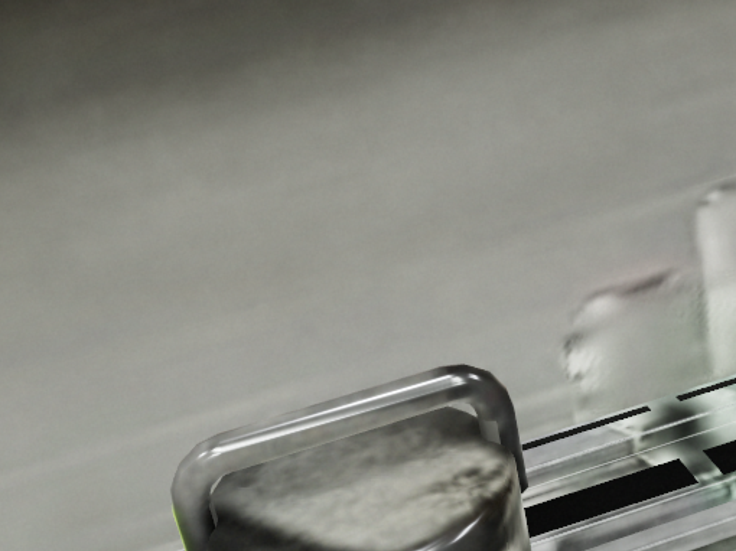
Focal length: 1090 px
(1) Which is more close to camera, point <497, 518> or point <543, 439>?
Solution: point <497, 518>
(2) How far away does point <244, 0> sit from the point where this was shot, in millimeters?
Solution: approximately 508 mm
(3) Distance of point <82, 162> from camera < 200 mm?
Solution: no
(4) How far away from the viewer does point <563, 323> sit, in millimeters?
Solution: approximately 602 mm
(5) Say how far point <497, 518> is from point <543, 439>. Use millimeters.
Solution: approximately 385 mm
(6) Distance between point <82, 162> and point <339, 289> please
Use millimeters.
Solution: approximately 144 mm
